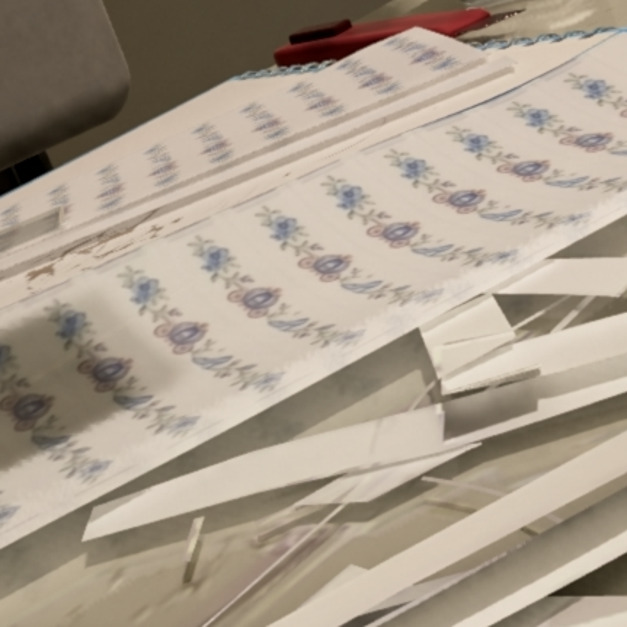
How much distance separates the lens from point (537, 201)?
308mm

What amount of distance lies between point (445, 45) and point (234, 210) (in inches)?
6.27

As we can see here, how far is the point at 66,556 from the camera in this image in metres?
0.227

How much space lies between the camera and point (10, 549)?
0.238 meters

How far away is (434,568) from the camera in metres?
0.150

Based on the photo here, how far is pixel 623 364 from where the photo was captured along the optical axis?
21.2 centimetres

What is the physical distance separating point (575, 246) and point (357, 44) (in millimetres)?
314

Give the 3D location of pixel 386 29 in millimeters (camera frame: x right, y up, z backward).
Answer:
(32, 124, -568)

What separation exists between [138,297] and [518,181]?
4.01 inches

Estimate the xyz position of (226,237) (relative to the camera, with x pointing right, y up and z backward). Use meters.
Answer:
(-0.023, 0.019, -0.323)

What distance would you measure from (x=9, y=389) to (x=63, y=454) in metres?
0.037

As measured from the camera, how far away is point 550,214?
11.67 inches

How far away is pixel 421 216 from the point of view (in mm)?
320

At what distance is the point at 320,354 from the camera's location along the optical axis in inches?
10.22
